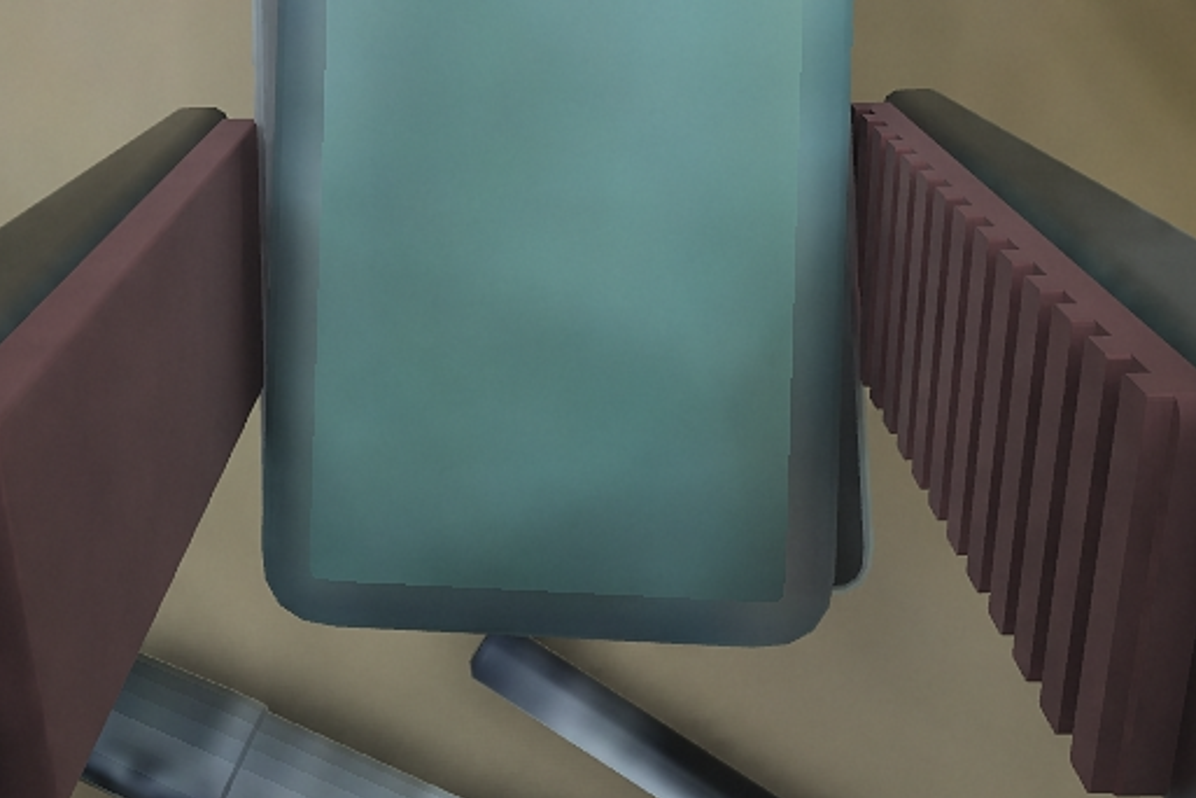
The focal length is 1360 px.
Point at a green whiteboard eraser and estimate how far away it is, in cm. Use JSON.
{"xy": [660, 388], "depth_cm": 9.5}
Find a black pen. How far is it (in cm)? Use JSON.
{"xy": [586, 726], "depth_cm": 19.6}
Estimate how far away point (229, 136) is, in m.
0.100
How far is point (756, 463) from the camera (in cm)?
9.5
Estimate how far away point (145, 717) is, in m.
0.190
